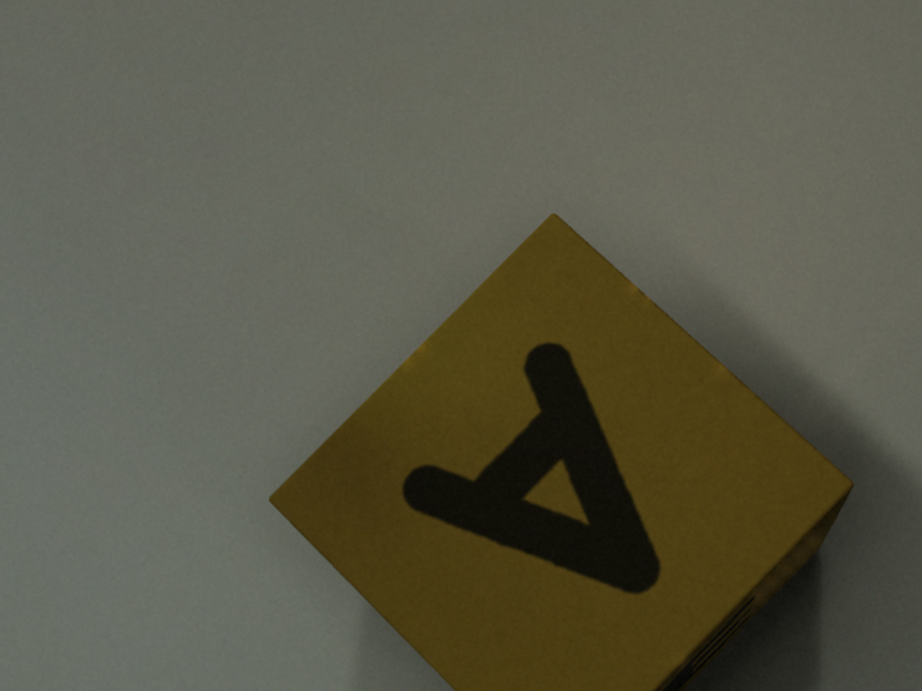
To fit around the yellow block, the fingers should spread 0.053 m.
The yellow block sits 0.158 m from the camera.
